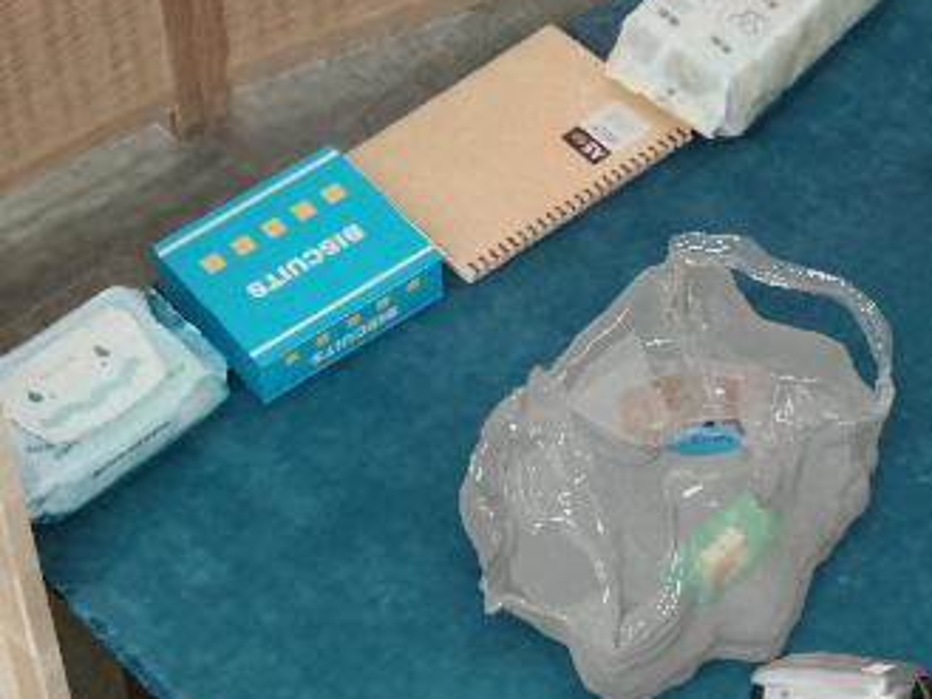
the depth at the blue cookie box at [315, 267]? 2.35 metres.
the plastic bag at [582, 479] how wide 0.24 metres.
